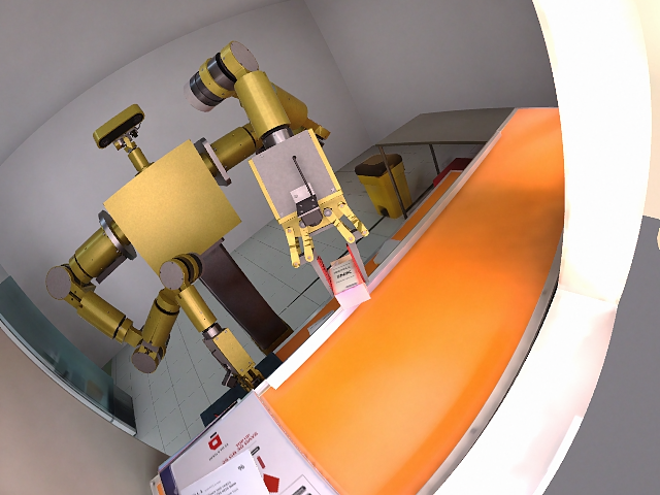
the leaflet at pixel 212,450 z distance from camera ... 13.4 in
the small ink box at pixel 347,278 z distance from camera ... 15.4 in
the point at 105,461 z distance from camera ... 11.0 in
the long grey rail at pixel 414,235 z distance from camera ... 21.0 in
the point at 114,447 z distance from camera ... 13.1 in
the point at 498,485 z distance from camera ... 6.3 in
the point at 220,344 depth from viewpoint ... 19.7 in
the point at 586,372 observed depth ... 7.5 in
